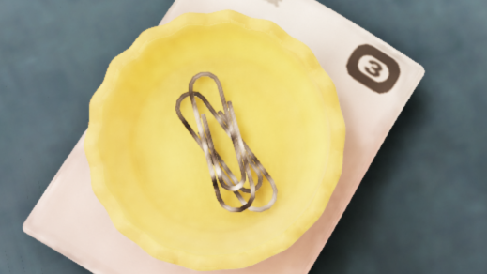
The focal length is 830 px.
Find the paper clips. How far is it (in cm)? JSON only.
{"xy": [233, 139], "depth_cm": 16.1}
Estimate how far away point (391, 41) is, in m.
0.197
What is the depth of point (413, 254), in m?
0.188
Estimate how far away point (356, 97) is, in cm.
16.9
